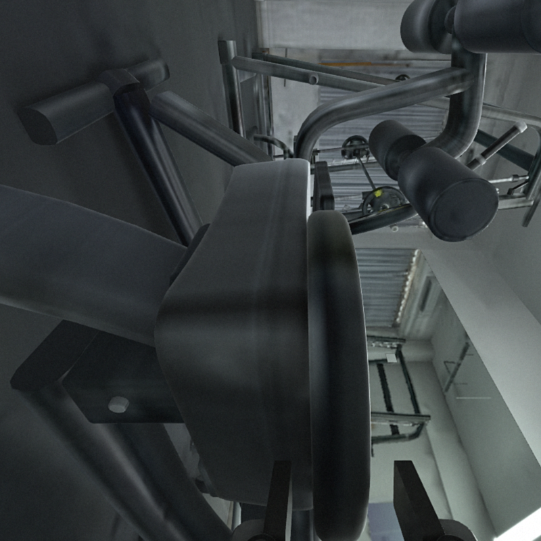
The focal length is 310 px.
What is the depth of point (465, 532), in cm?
11.0
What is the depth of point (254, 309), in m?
0.16
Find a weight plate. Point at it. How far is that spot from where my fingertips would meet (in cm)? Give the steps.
Where the fingertips would meet: at (342, 479), depth ~ 14.6 cm
Weight plate: at (342, 479), depth ~ 12.9 cm
Ahead = object depth - fingertip depth = 12.9 - 14.6 = -1.7 cm
Right of the fingertips ~ -0.2 cm
Down from the fingertips ~ -1.1 cm
Straight-line distance = sqrt(ahead**2 + right**2 + down**2) = sqrt((-1.7)**2 + (-0.2)**2 + (-1.1)**2) = 2.0 cm
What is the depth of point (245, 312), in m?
0.15
